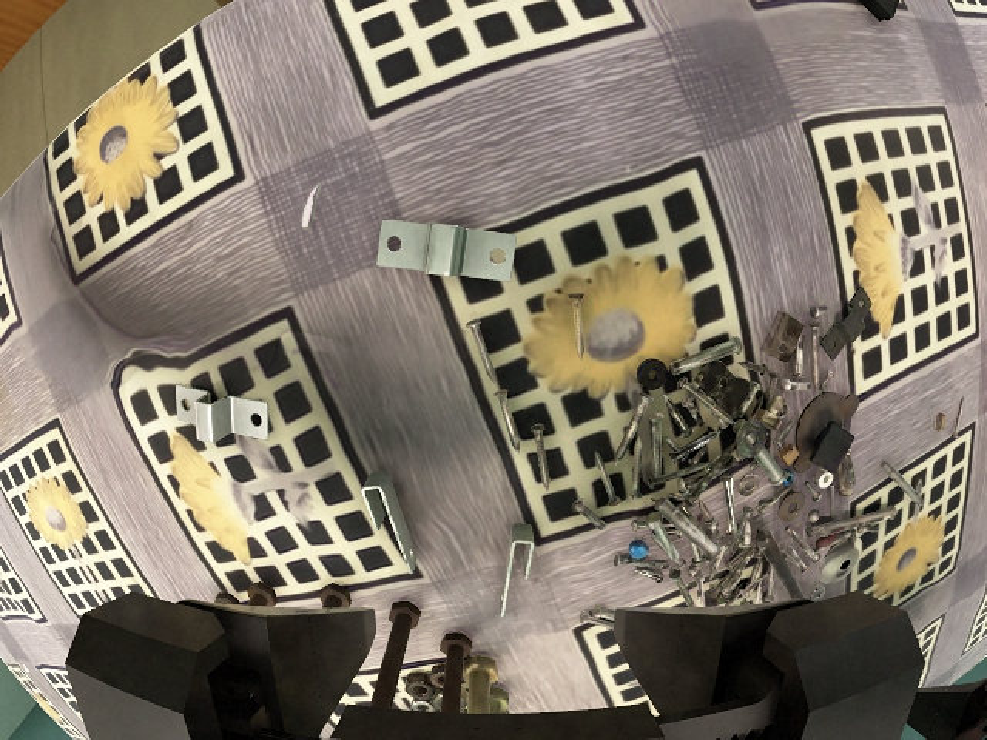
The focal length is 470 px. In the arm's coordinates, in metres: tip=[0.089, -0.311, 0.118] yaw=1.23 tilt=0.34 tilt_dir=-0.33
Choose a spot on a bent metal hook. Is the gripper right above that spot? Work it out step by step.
Bent metal hook: at (518, 532)
Spot straight below the gripper: (494, 551)
Error right in the picture: about 0.010 m
Error up in the picture: about 0.015 m
Picture right, in the arm's axes = (cos(yaw), sin(yaw)) = (cos(1.23), sin(1.23)) = (0.334, 0.942)
Picture up, in the arm's axes = (-sin(yaw), cos(yaw)) = (-0.942, 0.334)
Move = error right * picture right + error up * picture up = 0.010 * (0.334, 0.942) + 0.015 * (-0.942, 0.334) = (-0.011, 0.014) m
New position = tip + move = (0.089, -0.311) + (-0.011, 0.014) = (0.078, -0.297) m
Length of the move = sqrt((-0.011)^2 + 0.014^2) = 0.018 m
Lined up (within 0.02 m)? 0.018 < 0.02, so yes
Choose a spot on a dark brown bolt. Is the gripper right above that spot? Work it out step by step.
Dark brown bolt: at (454, 657)
Spot straight below the gripper: (494, 551)
Error right in the picture: about -0.019 m
Error up in the picture: about -0.056 m
Picture right, in the arm's axes = (cos(yaw), sin(yaw)) = (cos(1.23), sin(1.23)) = (0.334, 0.942)
Picture up, in the arm's axes = (-sin(yaw), cos(yaw)) = (-0.942, 0.334)
Move = error right * picture right + error up * picture up = -0.019 * (0.334, 0.942) + (-0.056) * (-0.942, 0.334) = (0.046, -0.037) m
New position = tip + move = (0.089, -0.311) + (0.046, -0.037) = (0.135, -0.348) m
Length of the move = sqrt(0.046^2 + (-0.037)^2) = 0.059 m
Lined up (within 0.02 m)? 0.059 >= 0.02, so no
